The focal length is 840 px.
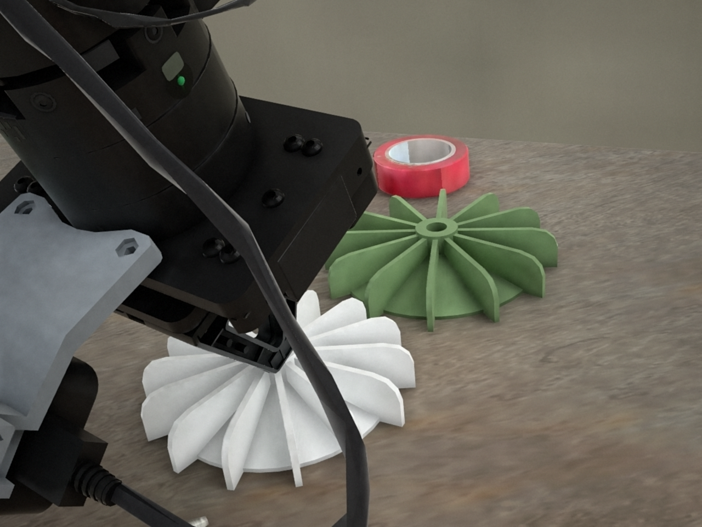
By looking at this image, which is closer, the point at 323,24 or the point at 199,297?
the point at 199,297

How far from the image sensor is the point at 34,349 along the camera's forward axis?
0.195 metres

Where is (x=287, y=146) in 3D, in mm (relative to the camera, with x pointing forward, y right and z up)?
(224, -17, 31)

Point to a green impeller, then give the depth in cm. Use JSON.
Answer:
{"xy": [433, 265], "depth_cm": 36.5}

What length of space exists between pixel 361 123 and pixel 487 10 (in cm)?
31.5

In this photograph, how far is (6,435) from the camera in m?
0.178

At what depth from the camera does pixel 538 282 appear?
368mm

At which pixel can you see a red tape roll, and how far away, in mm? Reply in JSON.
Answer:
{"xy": [408, 174], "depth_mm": 470}

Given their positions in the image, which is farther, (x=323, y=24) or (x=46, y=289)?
(x=323, y=24)

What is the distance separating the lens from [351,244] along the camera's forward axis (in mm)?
404

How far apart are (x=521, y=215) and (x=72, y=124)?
0.873 feet

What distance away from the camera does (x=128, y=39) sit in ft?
0.586

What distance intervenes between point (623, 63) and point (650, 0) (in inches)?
3.98

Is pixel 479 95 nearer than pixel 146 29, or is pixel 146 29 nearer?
pixel 146 29

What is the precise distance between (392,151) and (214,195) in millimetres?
398

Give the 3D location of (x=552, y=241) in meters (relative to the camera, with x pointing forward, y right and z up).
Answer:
(0.387, 0.093, 0.010)

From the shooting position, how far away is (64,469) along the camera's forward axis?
0.196 metres

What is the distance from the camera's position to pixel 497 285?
1.233ft

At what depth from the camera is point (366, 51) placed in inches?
57.67
